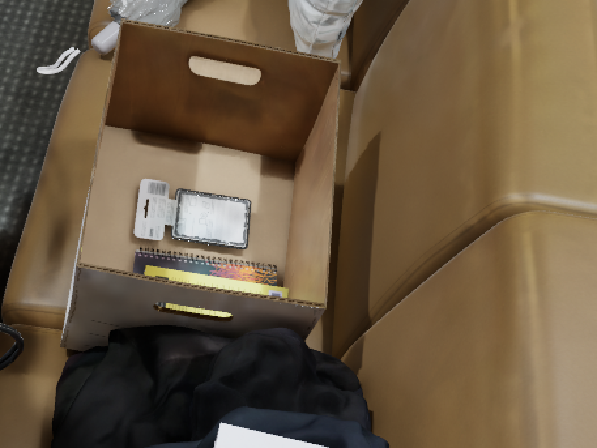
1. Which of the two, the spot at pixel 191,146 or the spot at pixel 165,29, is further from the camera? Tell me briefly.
That would be the spot at pixel 191,146.
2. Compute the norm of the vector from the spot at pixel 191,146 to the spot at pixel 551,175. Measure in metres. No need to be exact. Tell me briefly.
Approximately 0.6 m.
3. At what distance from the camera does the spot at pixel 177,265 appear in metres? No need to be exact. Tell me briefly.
Looks like 1.6 m.
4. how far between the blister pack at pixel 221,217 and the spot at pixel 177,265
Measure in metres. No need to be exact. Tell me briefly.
Roughly 0.1 m.
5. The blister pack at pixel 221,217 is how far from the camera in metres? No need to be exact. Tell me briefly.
Close to 1.7 m.
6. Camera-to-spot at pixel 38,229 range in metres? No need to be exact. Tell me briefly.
Its depth is about 1.7 m.
